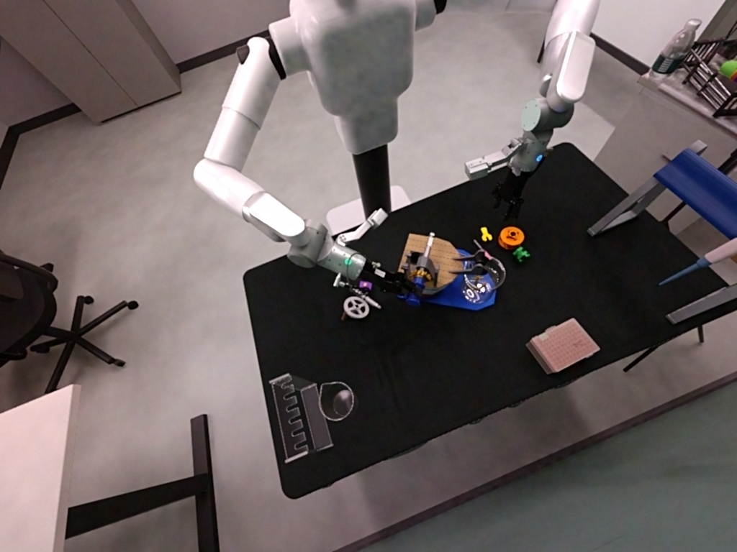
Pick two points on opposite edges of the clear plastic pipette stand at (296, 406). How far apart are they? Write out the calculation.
True size ≈ 15.4 cm
Opposite edges: (287, 373), (309, 454)
Size in the image = √((309 - 287)² + (454 - 373)²) = 84 px
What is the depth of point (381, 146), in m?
0.952
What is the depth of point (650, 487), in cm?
68.9
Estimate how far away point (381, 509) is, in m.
1.220
